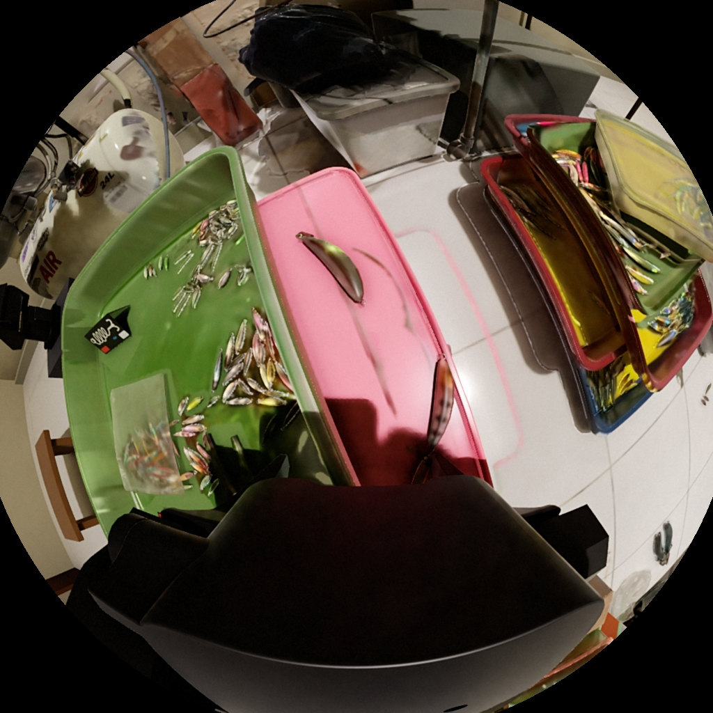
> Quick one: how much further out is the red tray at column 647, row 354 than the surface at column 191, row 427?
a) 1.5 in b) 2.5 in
a) 1.5 in
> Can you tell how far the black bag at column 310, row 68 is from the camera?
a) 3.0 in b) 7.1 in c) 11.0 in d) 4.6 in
b) 7.1 in
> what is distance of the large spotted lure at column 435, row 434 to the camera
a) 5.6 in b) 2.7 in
a) 5.6 in
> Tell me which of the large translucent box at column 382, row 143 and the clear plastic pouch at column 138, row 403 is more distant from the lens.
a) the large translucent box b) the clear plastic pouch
a) the large translucent box
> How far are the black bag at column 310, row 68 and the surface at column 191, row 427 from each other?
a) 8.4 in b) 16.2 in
b) 16.2 in
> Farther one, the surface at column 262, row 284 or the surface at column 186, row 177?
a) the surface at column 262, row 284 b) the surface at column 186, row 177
b) the surface at column 186, row 177
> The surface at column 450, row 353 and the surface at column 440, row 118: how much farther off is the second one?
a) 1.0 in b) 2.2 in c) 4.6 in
c) 4.6 in
